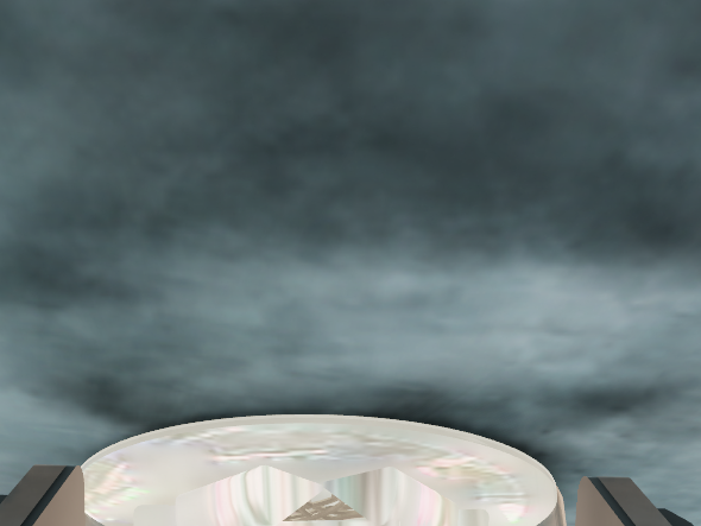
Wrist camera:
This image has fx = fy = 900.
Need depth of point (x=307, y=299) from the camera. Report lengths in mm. 114
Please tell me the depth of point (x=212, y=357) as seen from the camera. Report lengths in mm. 129
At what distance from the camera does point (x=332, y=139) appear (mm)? 87
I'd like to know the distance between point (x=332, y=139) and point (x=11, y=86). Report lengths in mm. 30
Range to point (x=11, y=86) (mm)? 80
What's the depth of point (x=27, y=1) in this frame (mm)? 72
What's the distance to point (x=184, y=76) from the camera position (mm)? 79
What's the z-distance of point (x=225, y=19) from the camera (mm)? 74
